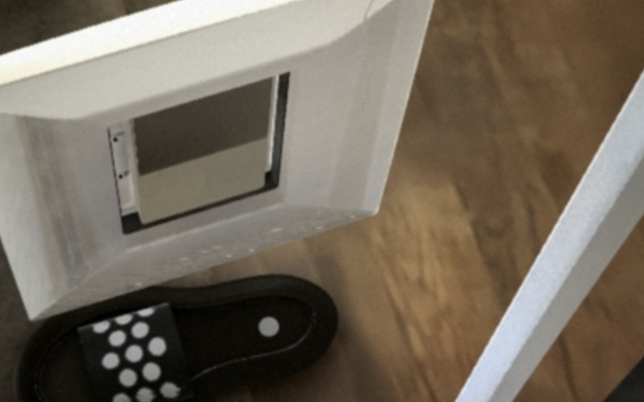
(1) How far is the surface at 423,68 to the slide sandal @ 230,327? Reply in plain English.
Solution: ~1.1 feet
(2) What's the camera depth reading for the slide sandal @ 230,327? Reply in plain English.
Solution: 5.2 feet or so.
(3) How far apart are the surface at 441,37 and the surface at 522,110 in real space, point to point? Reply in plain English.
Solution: Best guess: 0.4 feet.
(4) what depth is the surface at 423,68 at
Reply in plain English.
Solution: 5.6 feet.
